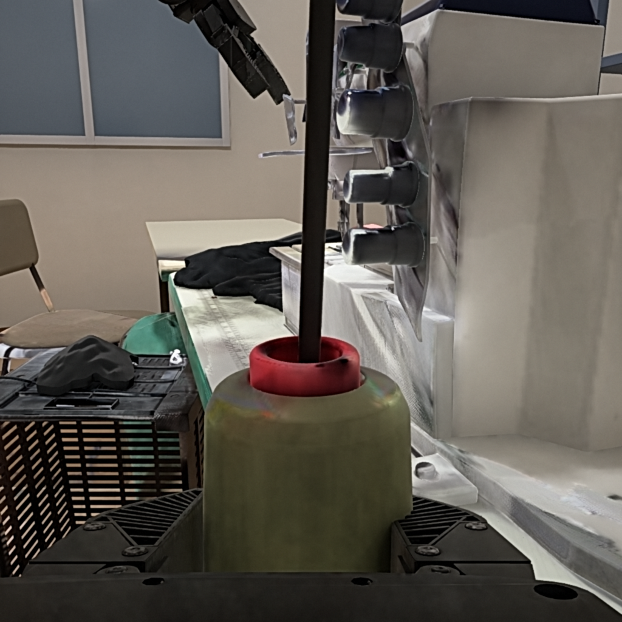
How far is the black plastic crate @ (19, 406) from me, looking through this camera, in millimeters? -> 868 mm.
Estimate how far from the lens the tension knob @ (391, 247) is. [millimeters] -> 315 mm.
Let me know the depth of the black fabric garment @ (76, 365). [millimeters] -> 935 mm.
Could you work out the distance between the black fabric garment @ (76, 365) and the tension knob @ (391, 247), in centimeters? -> 76.7 cm.
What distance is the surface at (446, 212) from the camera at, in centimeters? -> 35.3 cm.
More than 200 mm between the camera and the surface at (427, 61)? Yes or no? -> Yes.
